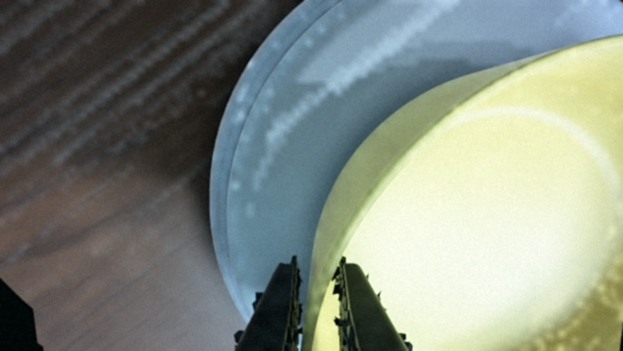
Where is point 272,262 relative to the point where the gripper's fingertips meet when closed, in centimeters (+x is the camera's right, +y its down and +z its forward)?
(-1.2, 0.3, 2.4)

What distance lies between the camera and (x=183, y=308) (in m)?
0.173

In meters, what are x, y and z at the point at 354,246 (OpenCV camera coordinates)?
(0.012, 0.019, 0.133)

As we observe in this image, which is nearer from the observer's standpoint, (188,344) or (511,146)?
(511,146)

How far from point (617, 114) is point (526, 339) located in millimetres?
71

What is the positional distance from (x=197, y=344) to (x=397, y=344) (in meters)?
0.120

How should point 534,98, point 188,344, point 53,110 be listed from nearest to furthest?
point 534,98 → point 53,110 → point 188,344

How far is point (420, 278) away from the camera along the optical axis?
140 mm

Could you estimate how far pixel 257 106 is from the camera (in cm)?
12.4

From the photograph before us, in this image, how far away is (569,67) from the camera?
106 mm

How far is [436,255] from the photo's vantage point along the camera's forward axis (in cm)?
13.8

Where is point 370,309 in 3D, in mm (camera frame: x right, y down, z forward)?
(10, 23, 85)

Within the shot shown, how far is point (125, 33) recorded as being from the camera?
14.7 centimetres

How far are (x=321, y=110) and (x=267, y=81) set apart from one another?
1.5cm

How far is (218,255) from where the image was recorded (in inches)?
5.67

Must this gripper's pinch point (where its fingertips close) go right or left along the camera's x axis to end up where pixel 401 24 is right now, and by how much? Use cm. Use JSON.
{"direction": "right", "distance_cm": 2.1}

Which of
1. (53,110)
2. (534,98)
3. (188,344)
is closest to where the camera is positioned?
(534,98)

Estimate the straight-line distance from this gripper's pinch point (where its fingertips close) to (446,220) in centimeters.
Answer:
4.4

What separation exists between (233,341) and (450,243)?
8.9cm

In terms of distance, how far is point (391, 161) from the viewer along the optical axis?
8.0 centimetres

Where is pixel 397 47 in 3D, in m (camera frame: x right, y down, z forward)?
(0.022, -0.032, 0.126)

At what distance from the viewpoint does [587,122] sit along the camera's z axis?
13.2 centimetres

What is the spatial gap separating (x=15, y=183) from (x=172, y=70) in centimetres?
5.9

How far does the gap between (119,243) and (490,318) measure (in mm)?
118

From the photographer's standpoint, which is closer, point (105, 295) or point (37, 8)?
point (37, 8)

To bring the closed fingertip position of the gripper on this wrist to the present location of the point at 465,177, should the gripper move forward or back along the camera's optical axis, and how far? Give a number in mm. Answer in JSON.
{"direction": "forward", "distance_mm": 22}

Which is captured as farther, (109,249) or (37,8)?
(109,249)
